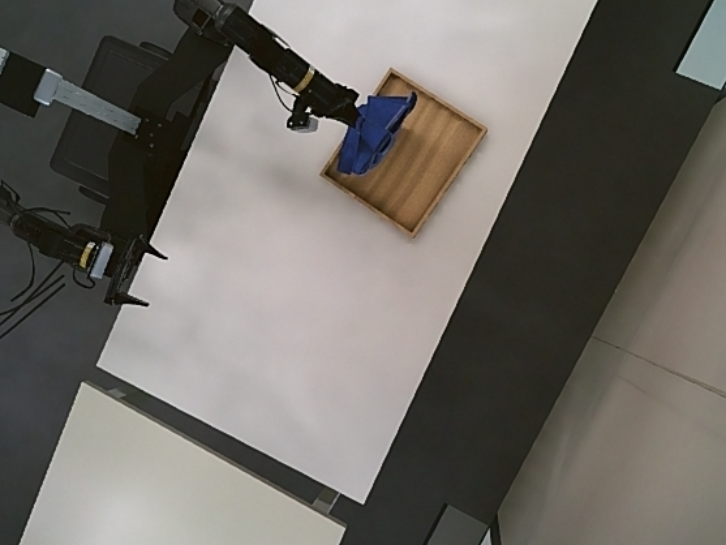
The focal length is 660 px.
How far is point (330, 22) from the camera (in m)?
1.527
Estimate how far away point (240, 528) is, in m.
1.544
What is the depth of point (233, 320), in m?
1.556
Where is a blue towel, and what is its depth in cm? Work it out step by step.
Position in the image: (379, 116)
Edges: (357, 121), (394, 141)
Apparent span = √((394 − 357)² + (141 − 121)²) = 42 px
Real span ≈ 8.6 cm
Distance from the camera = focal length × real span / apparent span = 660 × 8.6 / 42 = 135.1 cm
